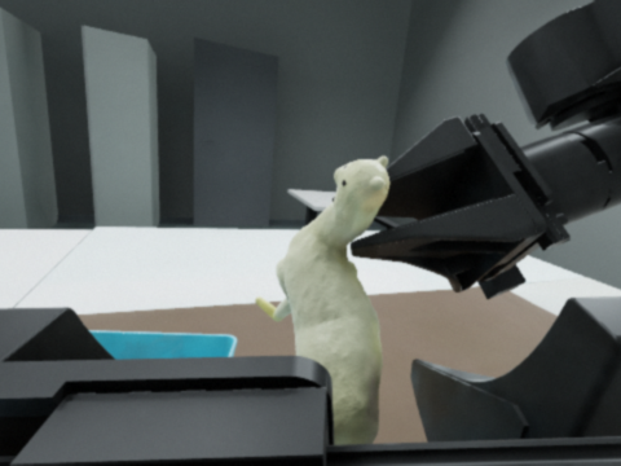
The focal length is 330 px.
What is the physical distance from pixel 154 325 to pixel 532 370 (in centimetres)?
67.0

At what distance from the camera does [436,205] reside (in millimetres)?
202

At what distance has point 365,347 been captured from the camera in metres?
0.14

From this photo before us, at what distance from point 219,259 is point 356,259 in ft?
1.38

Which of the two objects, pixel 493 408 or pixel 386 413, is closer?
pixel 493 408

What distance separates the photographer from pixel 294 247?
0.16 meters

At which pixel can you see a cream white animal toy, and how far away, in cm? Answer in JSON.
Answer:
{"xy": [324, 313], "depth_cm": 14.4}

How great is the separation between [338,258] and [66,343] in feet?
0.36

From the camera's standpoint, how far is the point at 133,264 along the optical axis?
0.90 metres

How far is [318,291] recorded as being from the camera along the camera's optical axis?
0.482 ft

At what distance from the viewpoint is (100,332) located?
431 mm

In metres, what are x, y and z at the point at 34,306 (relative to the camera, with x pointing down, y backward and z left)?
(0.133, -0.671, 0.492)

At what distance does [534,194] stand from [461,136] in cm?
4.5

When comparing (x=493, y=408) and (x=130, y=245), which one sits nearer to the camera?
(x=493, y=408)

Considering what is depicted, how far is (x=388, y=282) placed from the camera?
2.973 feet

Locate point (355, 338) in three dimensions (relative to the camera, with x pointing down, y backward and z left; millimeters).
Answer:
(44, -138, -20)

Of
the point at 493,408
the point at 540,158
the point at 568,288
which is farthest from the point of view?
the point at 568,288

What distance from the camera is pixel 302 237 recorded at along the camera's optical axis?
6.23 inches
